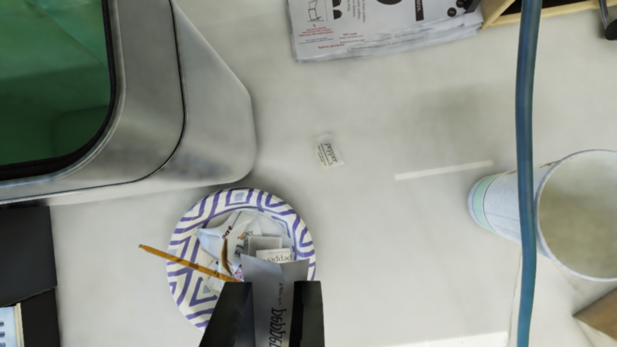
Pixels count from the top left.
From the camera, how far is point x=364, y=258, in cm? A rough figure will do. 31 cm
How far into the scene is point x=297, y=202, counting from the camera, in cm? A rough figure will do. 31 cm
Range to point x=306, y=75, in cm? A rough figure will do. 32 cm
Say which is nearer to the lens: point x=273, y=144 or point x=540, y=165. point x=540, y=165
Range to point x=363, y=178, in cm? A rough figure will do. 31 cm
How much is the distance from point x=540, y=165 to point x=306, y=75, in cm? A rough figure will do. 23 cm
